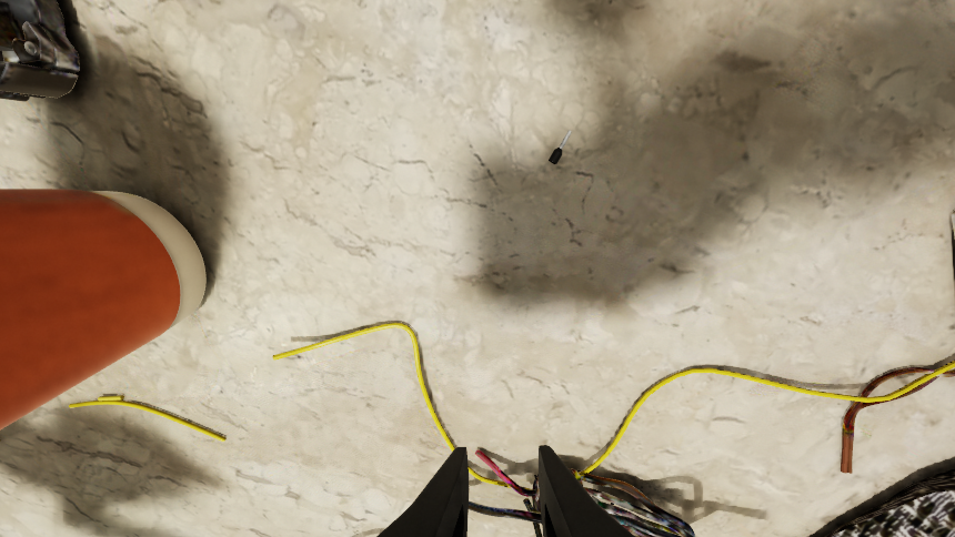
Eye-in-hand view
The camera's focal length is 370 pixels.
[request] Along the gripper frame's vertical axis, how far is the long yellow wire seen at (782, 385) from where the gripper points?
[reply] For the arm to point straight at the long yellow wire seen at (782, 385), its up/down shift in the gripper frame is 2.7 centimeters down.
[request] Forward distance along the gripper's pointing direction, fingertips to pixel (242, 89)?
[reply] Pixel (242, 89) is 9.5 centimeters ahead.
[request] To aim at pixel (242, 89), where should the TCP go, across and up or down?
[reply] 11.3 centimeters to the left and 11.2 centimeters up to line up with pixel (242, 89).
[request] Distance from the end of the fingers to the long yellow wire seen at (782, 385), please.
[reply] approx 17.3 centimeters
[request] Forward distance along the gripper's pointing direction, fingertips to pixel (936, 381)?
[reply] Around 9.0 centimeters to go.
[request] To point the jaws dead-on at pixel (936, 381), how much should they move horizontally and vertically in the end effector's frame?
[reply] To line the gripper up with pixel (936, 381) in its own frame, it should move 23.1 centimeters to the right and 2.6 centimeters down.
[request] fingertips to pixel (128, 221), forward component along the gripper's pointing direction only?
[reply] About 6.7 centimeters along the axis.
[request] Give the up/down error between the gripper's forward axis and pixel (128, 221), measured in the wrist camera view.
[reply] 5.9 centimeters up.
